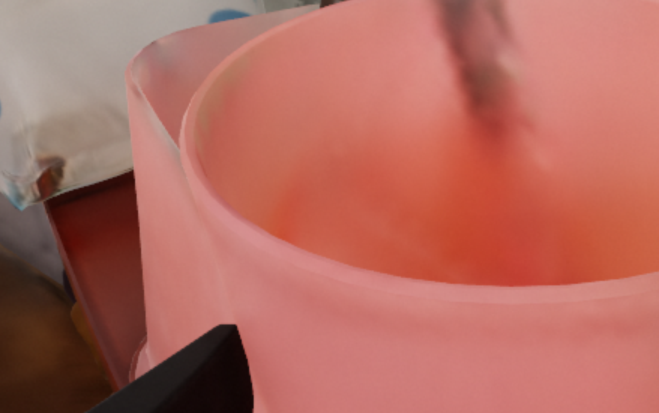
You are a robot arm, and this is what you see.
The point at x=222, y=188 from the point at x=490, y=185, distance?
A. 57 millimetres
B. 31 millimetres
A. 57 millimetres
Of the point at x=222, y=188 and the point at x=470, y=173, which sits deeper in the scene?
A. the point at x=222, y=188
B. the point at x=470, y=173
B. the point at x=470, y=173
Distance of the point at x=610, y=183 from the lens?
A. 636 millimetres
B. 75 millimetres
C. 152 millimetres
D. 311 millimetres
C. 152 millimetres
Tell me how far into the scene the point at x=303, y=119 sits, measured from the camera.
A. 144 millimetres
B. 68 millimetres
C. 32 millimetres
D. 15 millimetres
A. 144 millimetres
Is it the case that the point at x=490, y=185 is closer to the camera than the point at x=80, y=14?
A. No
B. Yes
B. Yes
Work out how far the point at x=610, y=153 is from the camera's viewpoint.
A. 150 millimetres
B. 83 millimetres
A. 150 millimetres
